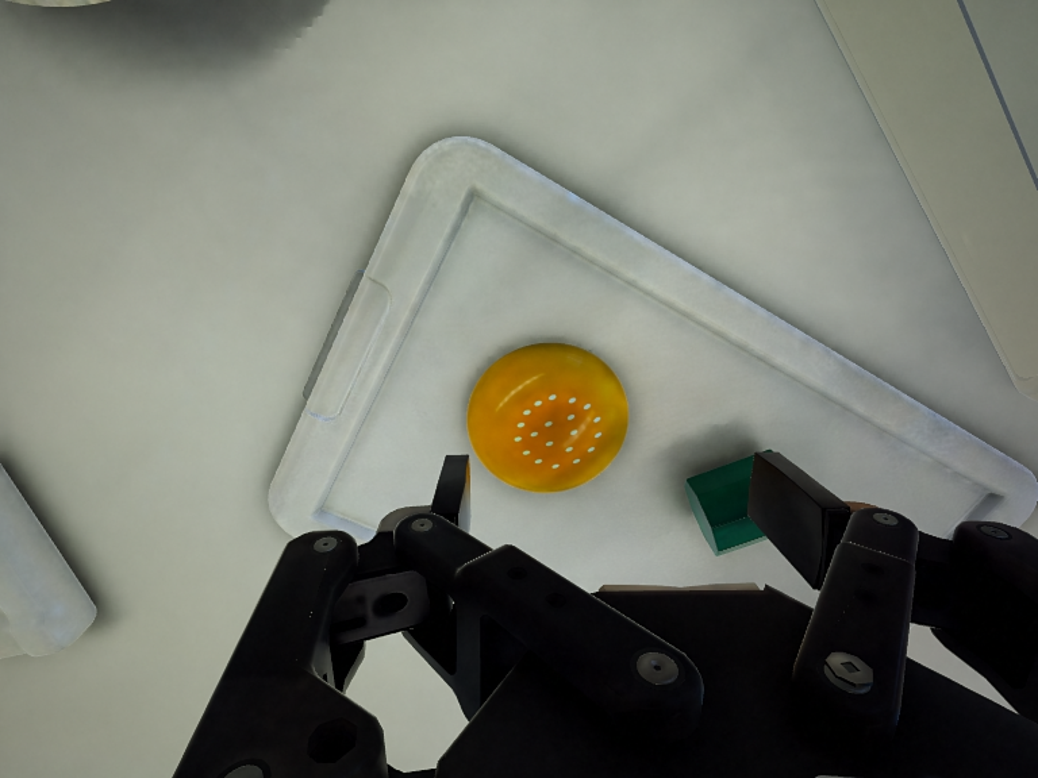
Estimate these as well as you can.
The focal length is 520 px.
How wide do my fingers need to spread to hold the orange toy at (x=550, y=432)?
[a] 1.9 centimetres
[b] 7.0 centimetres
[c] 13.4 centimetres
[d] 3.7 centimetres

[b]

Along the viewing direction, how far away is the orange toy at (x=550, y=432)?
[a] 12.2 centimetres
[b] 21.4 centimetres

[b]

